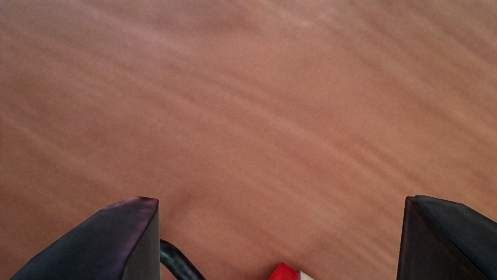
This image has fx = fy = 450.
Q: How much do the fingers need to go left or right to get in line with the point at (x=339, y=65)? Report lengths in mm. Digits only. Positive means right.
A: +31
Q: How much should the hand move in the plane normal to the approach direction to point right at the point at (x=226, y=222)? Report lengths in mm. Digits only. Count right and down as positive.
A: [-17, +37]
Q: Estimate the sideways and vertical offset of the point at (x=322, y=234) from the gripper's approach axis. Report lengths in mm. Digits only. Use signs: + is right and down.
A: [+26, +41]
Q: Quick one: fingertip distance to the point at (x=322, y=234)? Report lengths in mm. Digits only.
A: 111
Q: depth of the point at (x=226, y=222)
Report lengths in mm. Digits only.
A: 205
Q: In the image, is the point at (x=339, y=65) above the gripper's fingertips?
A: yes
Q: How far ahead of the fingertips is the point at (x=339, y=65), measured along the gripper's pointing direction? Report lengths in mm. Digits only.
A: 101
